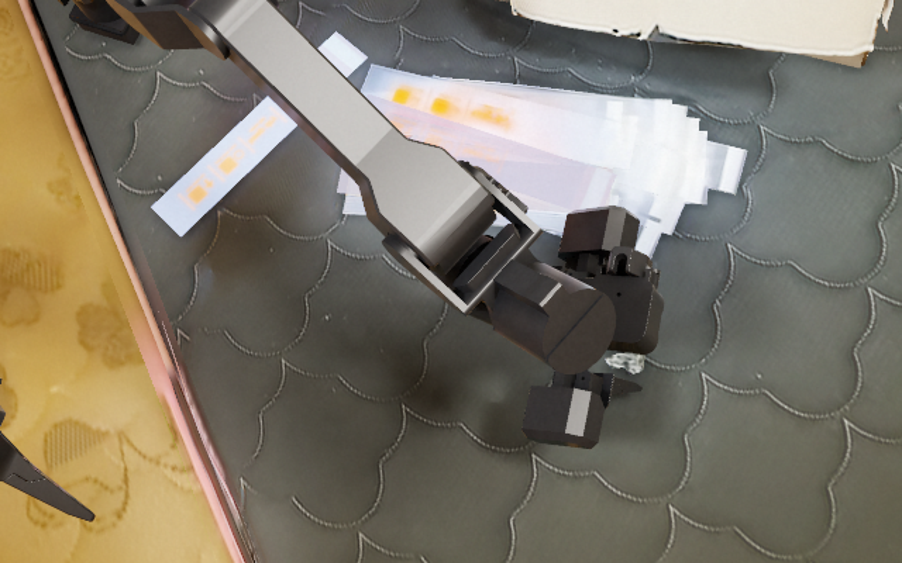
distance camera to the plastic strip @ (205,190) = 35.1 in
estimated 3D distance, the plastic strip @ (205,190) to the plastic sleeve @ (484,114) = 10.7 in
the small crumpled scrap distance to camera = 31.2 in
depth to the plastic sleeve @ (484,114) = 34.5 in
